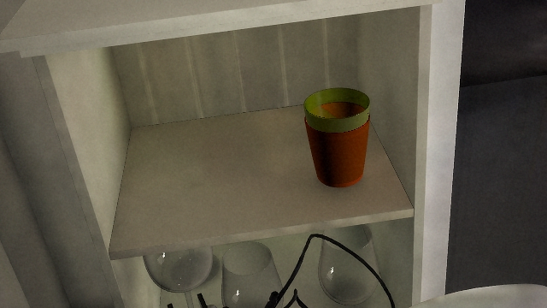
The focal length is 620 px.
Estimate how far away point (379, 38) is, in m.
0.746
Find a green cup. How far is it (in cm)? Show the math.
Location: (333, 105)
Opposite edges: (304, 109), (369, 109)
Span in pixels = 369 - 304 = 65 px
Physical span ≈ 7.3 cm
Depth = focal length * physical span / span in pixels = 620 * 7.3 / 65 = 69.6 cm
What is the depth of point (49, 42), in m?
0.533
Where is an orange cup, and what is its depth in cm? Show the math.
Location: (334, 153)
Opposite edges: (311, 152), (366, 150)
Span in pixels = sqrt((366 - 311)^2 + (152 - 150)^2) = 55 px
Physical span ≈ 6.5 cm
Depth = focal length * physical span / span in pixels = 620 * 6.5 / 55 = 73.3 cm
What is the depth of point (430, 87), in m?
0.967
